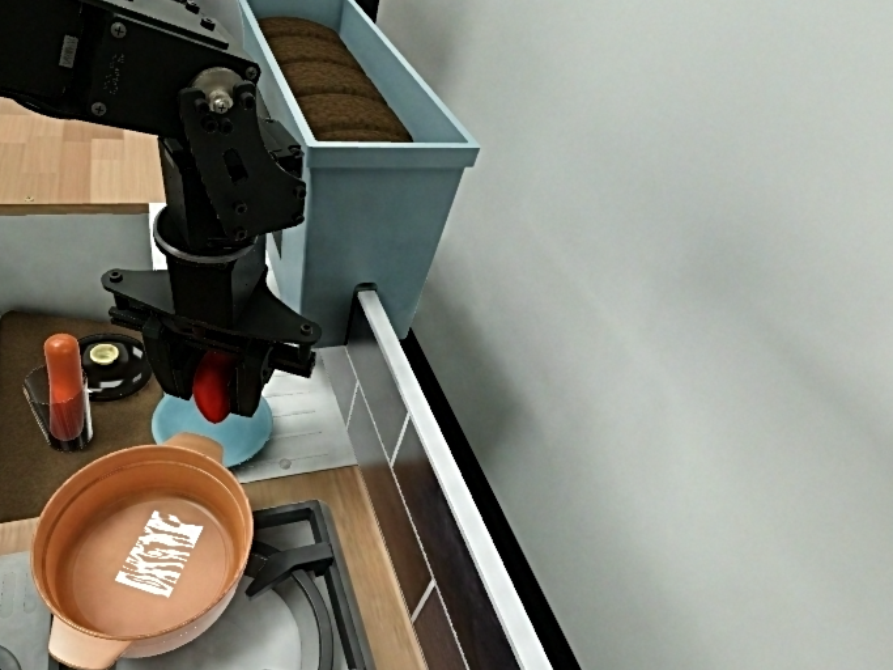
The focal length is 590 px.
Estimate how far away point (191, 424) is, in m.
0.385
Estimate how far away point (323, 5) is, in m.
0.466
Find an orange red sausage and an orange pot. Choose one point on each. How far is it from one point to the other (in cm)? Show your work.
Orange red sausage: pixel (67, 350), depth ≈ 44.7 cm
Orange pot: pixel (140, 576), depth ≈ 27.8 cm
Gap in the image plane ≈ 16.2 cm
Depth gap = 44.7 - 27.8 = 16.9 cm
Straight-line distance = sqrt(gap in the image plane^2 + depth gap^2) = sqrt(16.2^2 + 16.9^2) = 23.4 cm
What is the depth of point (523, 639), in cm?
22.4
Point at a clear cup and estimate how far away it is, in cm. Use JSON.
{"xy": [71, 416], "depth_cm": 47.5}
